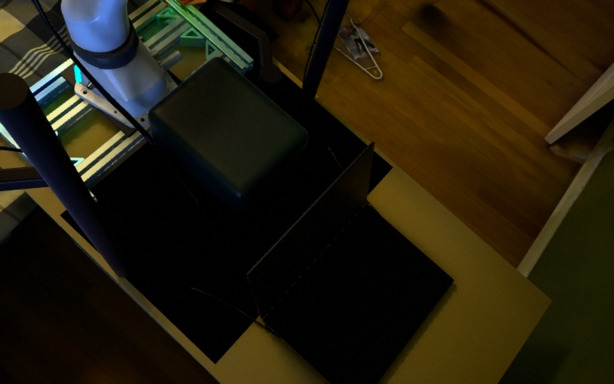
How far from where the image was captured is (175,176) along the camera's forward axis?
111.9 cm

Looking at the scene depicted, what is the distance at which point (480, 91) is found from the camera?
2269 millimetres

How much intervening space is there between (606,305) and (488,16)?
60.78 inches

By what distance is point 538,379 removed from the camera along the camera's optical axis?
132.7 cm

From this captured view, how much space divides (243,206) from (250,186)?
0.181 ft

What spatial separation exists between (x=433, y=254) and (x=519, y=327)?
0.783 feet

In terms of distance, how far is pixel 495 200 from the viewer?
210.0cm

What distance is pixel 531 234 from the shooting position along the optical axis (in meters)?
2.074

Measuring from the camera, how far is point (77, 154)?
113.5 centimetres

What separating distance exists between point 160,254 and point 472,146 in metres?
1.474

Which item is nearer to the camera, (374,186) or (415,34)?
(374,186)

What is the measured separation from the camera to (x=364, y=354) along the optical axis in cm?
107.4

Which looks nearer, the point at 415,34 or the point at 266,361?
the point at 266,361

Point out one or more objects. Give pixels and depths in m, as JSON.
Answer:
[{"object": "laptop", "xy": [377, 315], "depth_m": 1.106}, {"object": "dark rounded box", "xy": [227, 118], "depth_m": 1.083}]

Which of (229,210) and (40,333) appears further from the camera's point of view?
(40,333)

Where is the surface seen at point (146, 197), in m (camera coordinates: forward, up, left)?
(1.126, -0.011, 0.334)

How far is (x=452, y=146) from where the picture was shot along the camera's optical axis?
215.1cm

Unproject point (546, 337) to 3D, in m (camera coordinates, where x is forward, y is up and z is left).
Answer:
(1.451, -0.389, -0.642)
